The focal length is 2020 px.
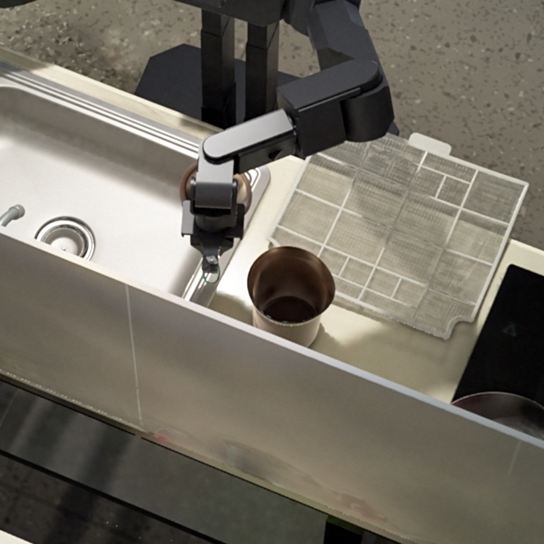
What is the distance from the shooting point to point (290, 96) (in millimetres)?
3233

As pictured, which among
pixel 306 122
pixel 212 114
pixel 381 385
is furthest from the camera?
pixel 212 114

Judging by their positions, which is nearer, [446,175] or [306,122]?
[306,122]

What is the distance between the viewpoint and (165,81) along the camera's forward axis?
464.9 cm

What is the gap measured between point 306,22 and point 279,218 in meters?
0.382

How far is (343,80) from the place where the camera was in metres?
3.243

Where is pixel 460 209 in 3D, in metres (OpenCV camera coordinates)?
(0.346, -0.114, 3.704)

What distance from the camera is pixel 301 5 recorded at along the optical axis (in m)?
3.554

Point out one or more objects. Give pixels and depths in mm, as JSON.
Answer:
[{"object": "brown container", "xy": [295, 300], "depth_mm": 3624}]

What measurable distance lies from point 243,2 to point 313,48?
0.180m

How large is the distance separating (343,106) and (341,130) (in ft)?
0.129

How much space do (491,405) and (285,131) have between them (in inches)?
25.59

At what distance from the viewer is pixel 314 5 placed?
3.511 metres

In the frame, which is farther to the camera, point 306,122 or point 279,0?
point 279,0

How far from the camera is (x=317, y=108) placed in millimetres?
3216

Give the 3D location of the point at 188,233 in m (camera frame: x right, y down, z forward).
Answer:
(-0.135, -0.062, 3.267)

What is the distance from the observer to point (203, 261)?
10.576 ft

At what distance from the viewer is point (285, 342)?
291.3cm
